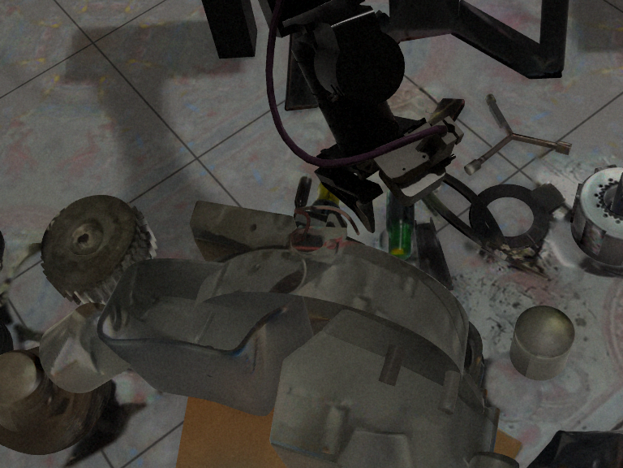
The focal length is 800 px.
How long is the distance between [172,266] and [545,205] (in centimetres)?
48.2

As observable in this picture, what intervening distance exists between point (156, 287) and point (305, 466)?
8.09 inches

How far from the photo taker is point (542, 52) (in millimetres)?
1026

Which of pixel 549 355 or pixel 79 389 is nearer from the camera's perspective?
pixel 79 389

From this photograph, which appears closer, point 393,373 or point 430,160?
point 430,160

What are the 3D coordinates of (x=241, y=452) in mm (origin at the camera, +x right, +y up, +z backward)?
(-74, -228, -838)

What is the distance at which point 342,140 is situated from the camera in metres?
0.714

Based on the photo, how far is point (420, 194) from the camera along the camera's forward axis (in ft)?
2.127

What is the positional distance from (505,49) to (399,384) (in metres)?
0.523

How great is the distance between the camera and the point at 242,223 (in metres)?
0.650

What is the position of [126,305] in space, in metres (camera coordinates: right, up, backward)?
(-0.159, -0.062, -0.687)

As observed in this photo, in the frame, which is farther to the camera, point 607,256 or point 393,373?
point 607,256

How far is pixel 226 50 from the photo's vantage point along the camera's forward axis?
1.134 meters

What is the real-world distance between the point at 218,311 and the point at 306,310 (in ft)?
0.282

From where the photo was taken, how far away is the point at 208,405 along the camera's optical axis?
2.855 ft

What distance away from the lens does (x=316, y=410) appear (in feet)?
2.207

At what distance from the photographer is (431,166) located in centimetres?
64.3
